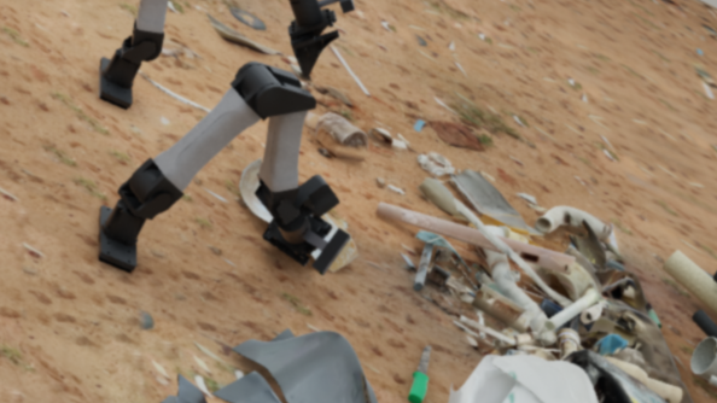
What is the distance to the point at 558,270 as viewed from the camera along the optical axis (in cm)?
478.7

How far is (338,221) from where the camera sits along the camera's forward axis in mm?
4572

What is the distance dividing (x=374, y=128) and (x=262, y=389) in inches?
61.96

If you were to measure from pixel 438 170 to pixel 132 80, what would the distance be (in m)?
0.880

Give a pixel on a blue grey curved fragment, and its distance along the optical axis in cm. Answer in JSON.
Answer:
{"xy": [191, 401], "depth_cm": 353.1}

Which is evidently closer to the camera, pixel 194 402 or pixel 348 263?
pixel 194 402

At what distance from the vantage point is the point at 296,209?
162.56 inches

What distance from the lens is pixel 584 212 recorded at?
5.360m

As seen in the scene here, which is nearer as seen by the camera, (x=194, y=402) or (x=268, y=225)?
(x=194, y=402)

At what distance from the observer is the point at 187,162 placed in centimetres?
395.4

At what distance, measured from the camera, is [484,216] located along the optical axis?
500.9 centimetres

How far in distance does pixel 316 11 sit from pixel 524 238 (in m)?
0.744

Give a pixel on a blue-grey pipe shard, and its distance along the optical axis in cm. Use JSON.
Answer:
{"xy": [254, 389], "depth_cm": 373.5}

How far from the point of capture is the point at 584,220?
529.5 cm

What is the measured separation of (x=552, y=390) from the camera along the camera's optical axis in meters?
3.887

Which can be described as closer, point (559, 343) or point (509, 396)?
point (509, 396)

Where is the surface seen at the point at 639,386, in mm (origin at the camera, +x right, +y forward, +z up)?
(555, 4419, -367)

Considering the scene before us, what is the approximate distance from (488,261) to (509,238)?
12.0 cm

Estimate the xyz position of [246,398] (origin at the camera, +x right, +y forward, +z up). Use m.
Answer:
(-0.185, 3.708, -0.328)

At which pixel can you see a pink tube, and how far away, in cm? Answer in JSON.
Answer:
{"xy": [418, 220], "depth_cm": 478.4}
